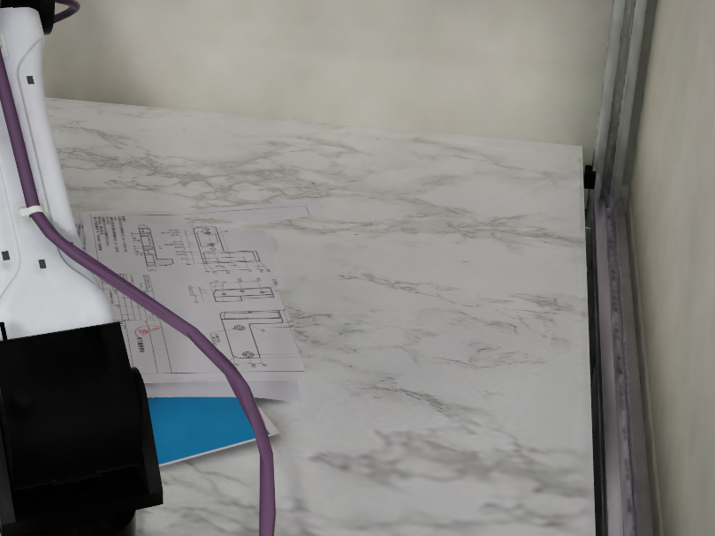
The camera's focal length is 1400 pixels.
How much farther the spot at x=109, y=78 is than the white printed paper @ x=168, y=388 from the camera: 50.3 cm.
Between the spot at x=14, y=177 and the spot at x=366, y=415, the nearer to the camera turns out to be the spot at x=14, y=177.
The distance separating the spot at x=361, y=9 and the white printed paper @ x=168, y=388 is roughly 56.8 cm.
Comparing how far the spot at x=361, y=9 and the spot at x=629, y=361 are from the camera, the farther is the spot at x=361, y=9.
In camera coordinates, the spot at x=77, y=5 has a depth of 110.5 cm.
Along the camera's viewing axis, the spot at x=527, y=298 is 112.1 cm out.
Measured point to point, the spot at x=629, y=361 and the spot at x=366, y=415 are 27.0 cm apart.
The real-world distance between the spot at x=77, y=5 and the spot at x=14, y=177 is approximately 41.2 cm.
